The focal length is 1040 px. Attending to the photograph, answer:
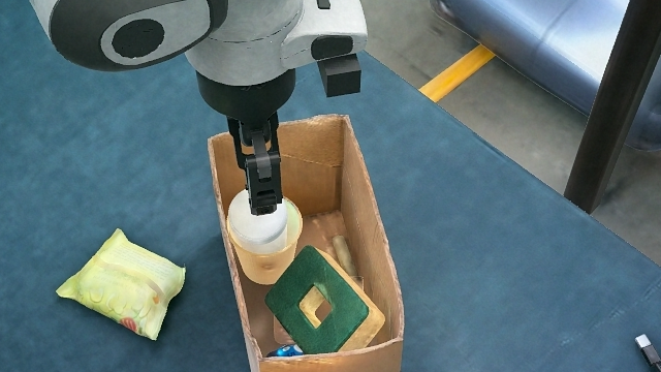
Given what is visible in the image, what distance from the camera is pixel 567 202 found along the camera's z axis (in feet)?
3.662

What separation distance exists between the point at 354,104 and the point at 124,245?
0.308 metres

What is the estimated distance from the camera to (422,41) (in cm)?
223.7

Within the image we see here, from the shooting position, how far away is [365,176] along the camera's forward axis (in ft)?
3.093

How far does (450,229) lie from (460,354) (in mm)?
143

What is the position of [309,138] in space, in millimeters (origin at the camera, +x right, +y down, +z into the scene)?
(-20, -45, 998)

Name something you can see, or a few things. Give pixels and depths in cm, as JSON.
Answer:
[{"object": "yellow packet", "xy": [132, 290], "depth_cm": 101.5}, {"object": "green rectangular block", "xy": [317, 270], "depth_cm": 95.0}]

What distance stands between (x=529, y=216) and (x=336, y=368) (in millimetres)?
332

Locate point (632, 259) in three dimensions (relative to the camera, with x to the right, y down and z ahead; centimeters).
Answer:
(31.2, 7.6, 107.7)

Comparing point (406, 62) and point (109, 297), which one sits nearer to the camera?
point (109, 297)

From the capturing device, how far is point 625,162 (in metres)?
2.066

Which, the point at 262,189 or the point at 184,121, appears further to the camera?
the point at 184,121

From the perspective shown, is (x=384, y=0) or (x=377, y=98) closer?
(x=377, y=98)

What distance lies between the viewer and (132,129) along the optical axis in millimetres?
1163

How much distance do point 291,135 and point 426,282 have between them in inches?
8.28

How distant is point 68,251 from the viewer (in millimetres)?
1075

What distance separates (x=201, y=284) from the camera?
1055 millimetres

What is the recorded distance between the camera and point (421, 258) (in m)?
1.075
